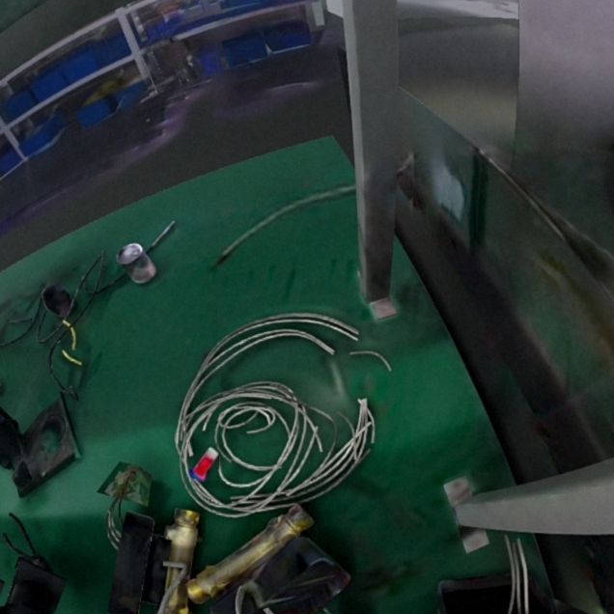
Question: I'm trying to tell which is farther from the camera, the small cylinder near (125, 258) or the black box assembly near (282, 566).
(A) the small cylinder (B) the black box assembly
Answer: (A)

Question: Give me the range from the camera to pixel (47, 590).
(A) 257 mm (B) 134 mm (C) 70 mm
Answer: (A)

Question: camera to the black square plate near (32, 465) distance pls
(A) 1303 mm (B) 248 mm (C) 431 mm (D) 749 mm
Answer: (C)

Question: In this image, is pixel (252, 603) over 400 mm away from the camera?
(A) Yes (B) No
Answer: (B)

